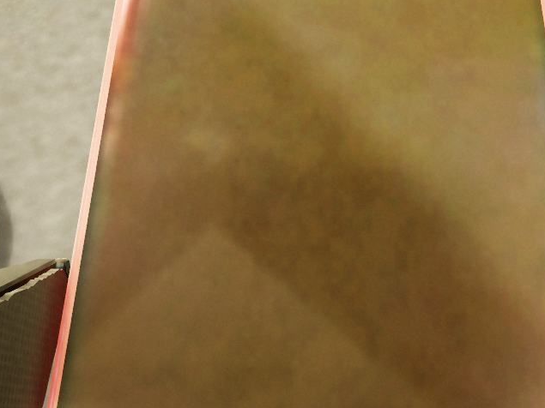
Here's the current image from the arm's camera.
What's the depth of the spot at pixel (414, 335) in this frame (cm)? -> 9.8 cm.
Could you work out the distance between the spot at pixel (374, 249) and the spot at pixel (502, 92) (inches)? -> 1.4 in.
